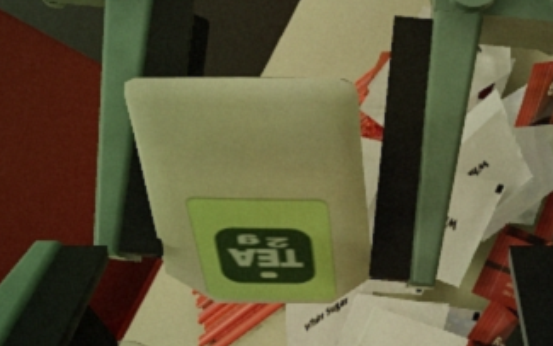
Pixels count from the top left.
Q1. The spot at pixel (x=215, y=285) vs the spot at pixel (x=45, y=324): is the first one farther from the camera?
A1. Yes

Q2. What is the direct line distance between the spot at pixel (x=45, y=324) and the tea bag @ (x=259, y=162)? No need to be exact. Don't use digits.
A2. Four centimetres

Q3. What is the Euclidean distance between the spot at pixel (x=164, y=171) and the spot at pixel (x=286, y=154)? No need to be exact. Don't use digits.
A3. Two centimetres

Q4. I'd like the distance from the camera to the spot at pixel (x=409, y=86). No need to be exact. Don't use digits.
A4. Twenty-one centimetres

